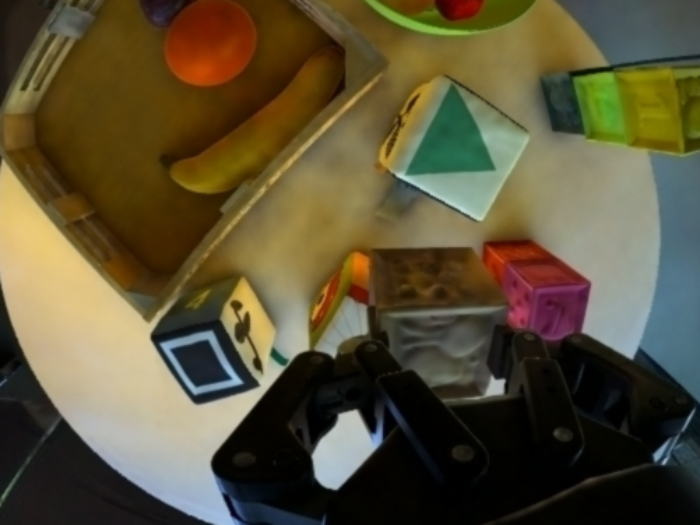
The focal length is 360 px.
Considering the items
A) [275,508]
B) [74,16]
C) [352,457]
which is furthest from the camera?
[352,457]

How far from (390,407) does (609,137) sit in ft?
0.84

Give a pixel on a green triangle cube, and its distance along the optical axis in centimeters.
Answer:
(451, 157), 21.9 centimeters

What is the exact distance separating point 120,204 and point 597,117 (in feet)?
1.42

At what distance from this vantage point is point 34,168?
0.26 m

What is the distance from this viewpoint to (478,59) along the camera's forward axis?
0.27 m

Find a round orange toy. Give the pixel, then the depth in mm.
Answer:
(208, 52), 205 mm

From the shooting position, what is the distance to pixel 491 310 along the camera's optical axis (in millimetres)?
134

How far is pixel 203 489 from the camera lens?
0.47 m

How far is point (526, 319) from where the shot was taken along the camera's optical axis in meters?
0.25

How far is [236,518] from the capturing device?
2.80 inches

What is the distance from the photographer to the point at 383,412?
9.5cm

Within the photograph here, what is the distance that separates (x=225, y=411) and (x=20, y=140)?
397 millimetres

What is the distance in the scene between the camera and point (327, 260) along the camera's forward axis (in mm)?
331

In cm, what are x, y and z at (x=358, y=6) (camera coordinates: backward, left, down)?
(-25.1, -0.7, -21.8)

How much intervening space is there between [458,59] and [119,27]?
0.32 m

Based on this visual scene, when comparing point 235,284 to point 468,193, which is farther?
point 235,284

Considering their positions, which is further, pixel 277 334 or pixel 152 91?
pixel 277 334

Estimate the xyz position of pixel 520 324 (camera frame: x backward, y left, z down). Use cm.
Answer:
(-25.3, -13.1, 4.8)
